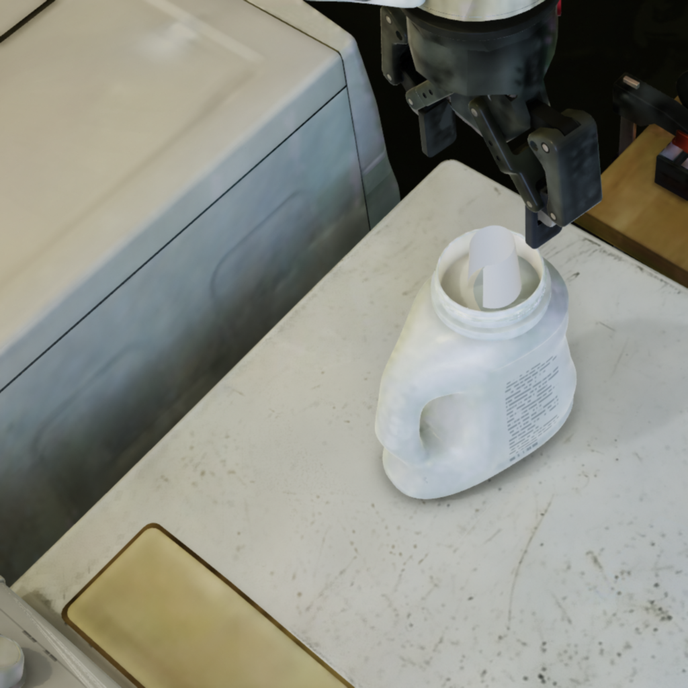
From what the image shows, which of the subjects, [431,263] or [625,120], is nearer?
[431,263]

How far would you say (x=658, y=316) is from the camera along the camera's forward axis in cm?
101.7

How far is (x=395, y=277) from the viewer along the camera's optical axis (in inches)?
41.97

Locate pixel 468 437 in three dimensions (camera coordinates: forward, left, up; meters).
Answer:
(0.908, -0.085, -0.064)

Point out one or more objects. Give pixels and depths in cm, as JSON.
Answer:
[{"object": "white detergent bottle", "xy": [496, 347], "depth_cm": 82.9}]

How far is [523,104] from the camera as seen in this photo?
0.66 m

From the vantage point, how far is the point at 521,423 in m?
0.92

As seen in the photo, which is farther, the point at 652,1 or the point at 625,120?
the point at 652,1

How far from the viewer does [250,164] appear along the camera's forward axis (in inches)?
42.55

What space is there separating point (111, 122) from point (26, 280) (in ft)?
0.54

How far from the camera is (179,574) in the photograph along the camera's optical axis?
94.2 cm

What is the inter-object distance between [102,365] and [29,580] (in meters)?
0.20

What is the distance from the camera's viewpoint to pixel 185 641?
0.91m

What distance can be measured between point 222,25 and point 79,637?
0.52m

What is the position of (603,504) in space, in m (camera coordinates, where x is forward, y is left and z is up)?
(0.940, -0.183, -0.114)

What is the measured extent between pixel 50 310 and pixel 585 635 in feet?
1.47

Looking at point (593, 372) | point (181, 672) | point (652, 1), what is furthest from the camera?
point (652, 1)

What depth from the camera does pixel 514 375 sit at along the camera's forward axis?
0.86 meters
